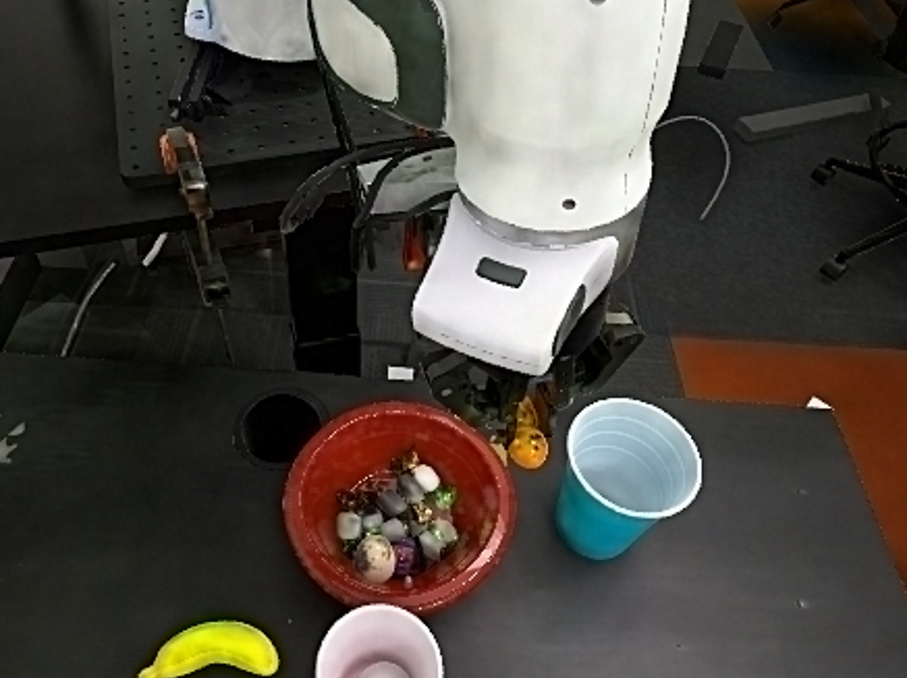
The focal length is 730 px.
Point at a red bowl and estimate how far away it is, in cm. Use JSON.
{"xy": [314, 542], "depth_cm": 54.0}
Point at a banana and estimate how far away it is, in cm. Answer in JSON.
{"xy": [216, 639], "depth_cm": 51.3}
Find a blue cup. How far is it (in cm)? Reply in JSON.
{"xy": [629, 463], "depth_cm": 59.3}
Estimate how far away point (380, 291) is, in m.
1.771
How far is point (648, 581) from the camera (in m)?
0.585
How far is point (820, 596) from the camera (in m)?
0.584
